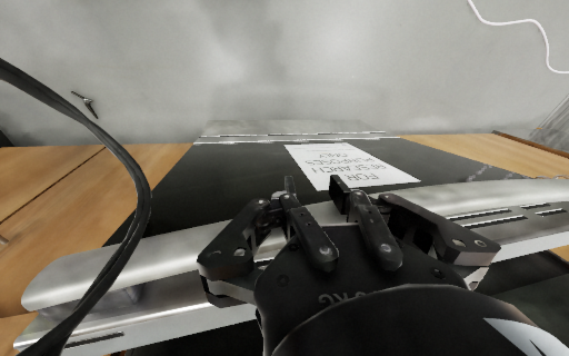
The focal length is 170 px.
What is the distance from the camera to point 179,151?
66.0 centimetres

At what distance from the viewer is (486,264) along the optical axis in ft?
0.252

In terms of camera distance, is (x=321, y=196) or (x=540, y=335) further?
(x=321, y=196)

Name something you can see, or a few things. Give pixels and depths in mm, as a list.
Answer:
- door (543, 165): 747 mm

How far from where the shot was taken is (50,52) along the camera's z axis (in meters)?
0.574

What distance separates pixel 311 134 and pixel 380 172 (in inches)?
14.04

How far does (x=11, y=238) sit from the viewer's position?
33.8 centimetres

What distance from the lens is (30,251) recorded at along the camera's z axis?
31.9cm

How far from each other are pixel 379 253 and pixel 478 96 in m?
1.572

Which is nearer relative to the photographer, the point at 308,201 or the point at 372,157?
the point at 308,201

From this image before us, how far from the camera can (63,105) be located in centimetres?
9.3

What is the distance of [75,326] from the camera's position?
0.201 ft

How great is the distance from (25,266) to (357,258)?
0.545 metres

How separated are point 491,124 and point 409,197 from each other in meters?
1.717

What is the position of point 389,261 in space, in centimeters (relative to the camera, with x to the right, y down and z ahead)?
(4.1, 3.3, 6.7)

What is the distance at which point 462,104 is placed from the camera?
3.423 feet

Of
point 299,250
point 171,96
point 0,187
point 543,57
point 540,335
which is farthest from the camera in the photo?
point 543,57

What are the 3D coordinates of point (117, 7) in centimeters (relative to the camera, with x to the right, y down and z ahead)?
(-53.1, -54.2, 54.7)
